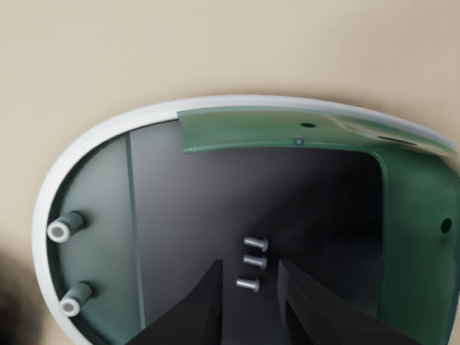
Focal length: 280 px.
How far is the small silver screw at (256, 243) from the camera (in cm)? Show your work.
Real size ≈ 1.0 cm
Endpoints: (244, 242), (268, 244)
Size in pixels = √((268 − 244)² + (244 − 242)²) = 24 px
Distance from the camera = focal length × real size ÷ size in pixels = 280 × 1.0 ÷ 24 = 11.7 cm
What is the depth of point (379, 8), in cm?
13.6
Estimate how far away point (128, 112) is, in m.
0.113
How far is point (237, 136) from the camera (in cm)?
8.6
